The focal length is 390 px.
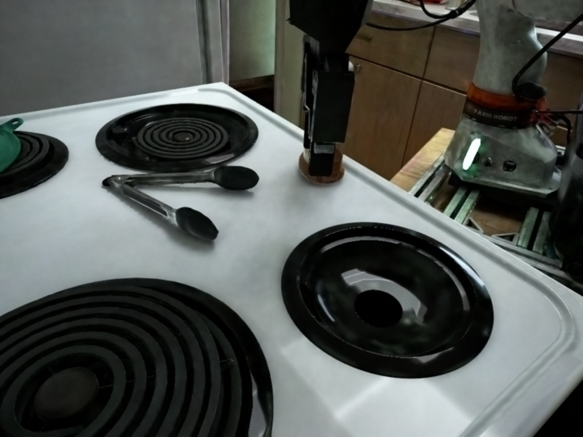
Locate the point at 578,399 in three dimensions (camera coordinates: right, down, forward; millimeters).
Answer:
(746, 470, 1026)

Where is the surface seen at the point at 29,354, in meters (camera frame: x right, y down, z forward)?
(-0.178, 0.093, 0.269)

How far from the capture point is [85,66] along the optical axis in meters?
0.858

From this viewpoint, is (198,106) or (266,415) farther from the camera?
(198,106)

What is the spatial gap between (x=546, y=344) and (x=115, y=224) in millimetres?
430

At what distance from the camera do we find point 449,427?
0.266 meters

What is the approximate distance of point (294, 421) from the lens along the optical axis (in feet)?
0.869

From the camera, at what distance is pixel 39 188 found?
48.3 cm

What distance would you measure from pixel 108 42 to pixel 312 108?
0.738 m

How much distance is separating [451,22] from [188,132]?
1263 mm

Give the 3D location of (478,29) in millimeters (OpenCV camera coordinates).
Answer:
(661, -667, 1395)

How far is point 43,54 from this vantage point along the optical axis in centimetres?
80.2

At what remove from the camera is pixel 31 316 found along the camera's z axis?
0.296m

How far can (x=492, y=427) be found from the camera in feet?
0.860

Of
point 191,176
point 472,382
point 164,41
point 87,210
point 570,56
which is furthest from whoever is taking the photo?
point 570,56

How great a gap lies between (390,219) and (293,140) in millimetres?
233

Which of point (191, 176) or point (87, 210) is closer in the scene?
point (87, 210)

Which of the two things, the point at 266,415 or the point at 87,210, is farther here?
the point at 87,210

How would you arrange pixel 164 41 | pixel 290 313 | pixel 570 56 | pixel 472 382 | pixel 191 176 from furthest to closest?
1. pixel 570 56
2. pixel 164 41
3. pixel 191 176
4. pixel 290 313
5. pixel 472 382

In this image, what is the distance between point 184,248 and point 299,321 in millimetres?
152

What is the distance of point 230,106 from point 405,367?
1.872 feet

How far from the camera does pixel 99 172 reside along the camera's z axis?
20.56 inches

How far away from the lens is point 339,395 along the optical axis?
0.282 metres
